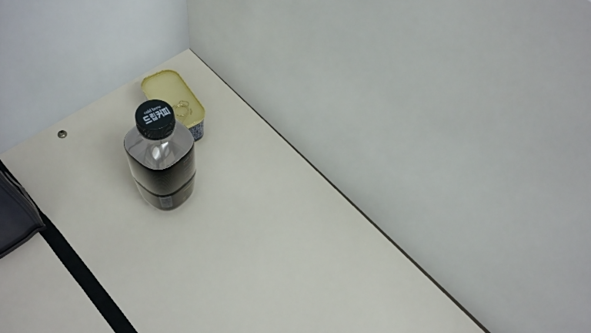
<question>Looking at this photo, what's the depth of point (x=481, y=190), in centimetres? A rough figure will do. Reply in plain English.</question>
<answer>Looks like 51cm.</answer>
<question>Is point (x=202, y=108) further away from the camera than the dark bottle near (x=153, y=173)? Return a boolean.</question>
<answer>True</answer>
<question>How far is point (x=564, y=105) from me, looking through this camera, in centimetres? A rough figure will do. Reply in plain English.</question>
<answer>The camera is 39cm from point (x=564, y=105).</answer>
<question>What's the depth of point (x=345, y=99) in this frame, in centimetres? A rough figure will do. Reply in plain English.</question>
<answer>About 59cm.</answer>
